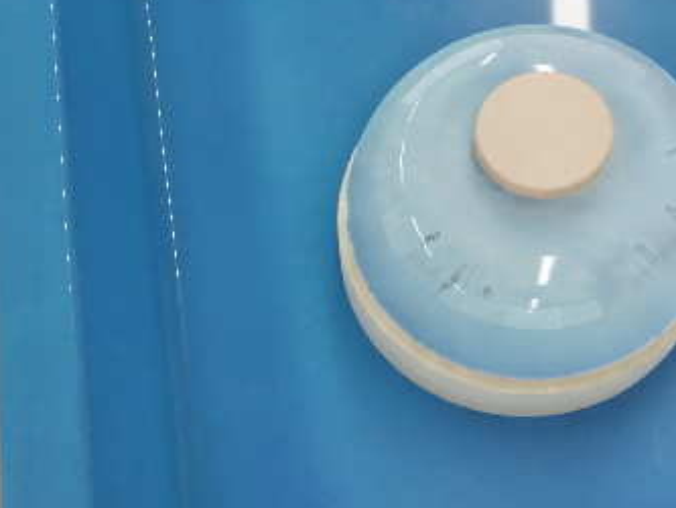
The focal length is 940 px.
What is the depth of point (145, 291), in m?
0.180
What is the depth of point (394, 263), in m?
0.148
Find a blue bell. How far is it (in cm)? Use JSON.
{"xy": [595, 212], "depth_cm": 13.8}
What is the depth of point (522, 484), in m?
0.165
